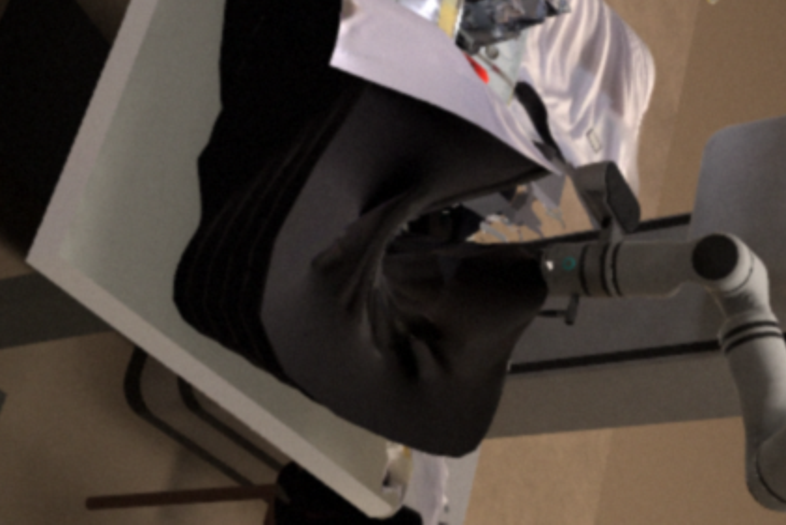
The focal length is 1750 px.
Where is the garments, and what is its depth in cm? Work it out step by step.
Position in the image: (443, 370)
Endpoints: (375, 435), (436, 24)
Size in the image = √((436 − 375)² + (435 − 24)²) = 416 px
True size ≈ 38.4 cm
Depth = focal length × true size ÷ size in the image = 1750 × 38.4 ÷ 416 = 161.5 cm
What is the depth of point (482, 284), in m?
1.747
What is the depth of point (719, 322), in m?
2.129
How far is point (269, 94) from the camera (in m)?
1.667
